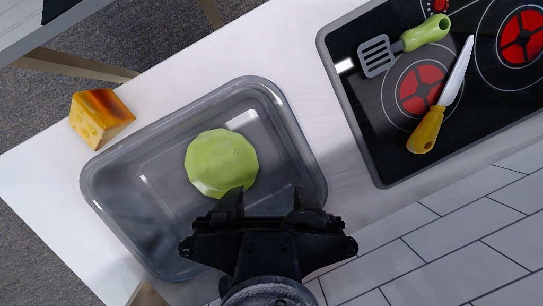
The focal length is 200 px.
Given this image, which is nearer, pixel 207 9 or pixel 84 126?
pixel 84 126

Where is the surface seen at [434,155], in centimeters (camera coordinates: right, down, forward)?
(19.0, 0.3, 23.5)

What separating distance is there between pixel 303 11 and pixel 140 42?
71.9 cm

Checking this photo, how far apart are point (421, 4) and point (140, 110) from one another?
11.72 inches

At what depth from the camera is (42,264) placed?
84.9 cm

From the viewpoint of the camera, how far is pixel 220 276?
0.259 metres

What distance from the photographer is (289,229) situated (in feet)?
0.374

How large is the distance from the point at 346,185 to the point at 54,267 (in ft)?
4.136

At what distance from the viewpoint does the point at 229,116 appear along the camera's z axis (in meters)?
0.270

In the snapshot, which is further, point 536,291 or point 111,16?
point 111,16

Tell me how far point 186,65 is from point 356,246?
20.9cm

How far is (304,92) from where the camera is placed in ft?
0.699

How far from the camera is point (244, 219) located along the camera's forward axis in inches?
5.38

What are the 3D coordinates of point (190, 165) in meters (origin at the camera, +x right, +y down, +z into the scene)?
(-0.111, 0.017, 0.275)

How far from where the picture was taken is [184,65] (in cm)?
19.9

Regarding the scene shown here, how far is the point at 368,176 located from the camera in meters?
0.241

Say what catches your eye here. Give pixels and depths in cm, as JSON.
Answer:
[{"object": "cheese wedge", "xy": [103, 117], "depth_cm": 17.6}, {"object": "utensil", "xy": [430, 125], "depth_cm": 20.8}, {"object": "spatula", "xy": [438, 30], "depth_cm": 18.5}, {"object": "green plate", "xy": [207, 160], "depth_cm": 27.9}]

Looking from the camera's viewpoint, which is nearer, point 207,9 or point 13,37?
point 13,37
